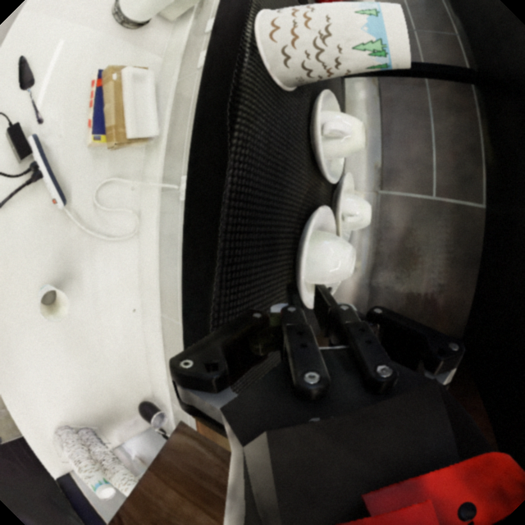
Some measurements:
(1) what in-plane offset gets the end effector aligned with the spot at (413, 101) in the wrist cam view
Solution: 0.254 m to the right / 0.273 m up
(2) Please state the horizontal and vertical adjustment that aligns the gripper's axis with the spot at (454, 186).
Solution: 0.307 m to the right / 0.109 m up
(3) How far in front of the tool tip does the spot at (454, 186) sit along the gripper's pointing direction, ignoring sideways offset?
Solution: 0.194 m
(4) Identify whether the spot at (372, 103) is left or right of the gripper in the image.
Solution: right
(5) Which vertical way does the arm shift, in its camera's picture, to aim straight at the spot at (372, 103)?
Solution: up
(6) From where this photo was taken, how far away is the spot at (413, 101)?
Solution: 0.331 m
